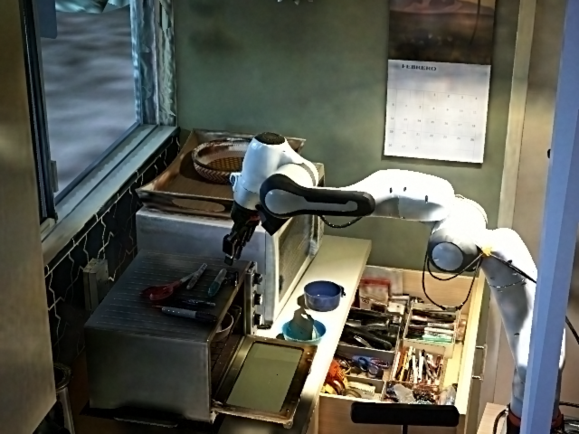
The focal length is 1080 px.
**Range to the wall calendar at (444, 76) in feet?**
11

**Please give distance of the scissors at (355, 358) from the surface at (354, 136). Measure in feet.**
2

**What's the spatial distance between the surface at (8, 61) and the surface at (377, 360) in feet?**
6

**Please verify whether the lens is less than 5 feet from the surface at (517, 171). Yes or no?**
no

**How far away does the blue bowl at (324, 290) sit from the point where this was shot in feet?**
10

**Say which is nearer to the lens: the surface at (8, 61) or the scissors at (355, 358).**
surface at (8, 61)

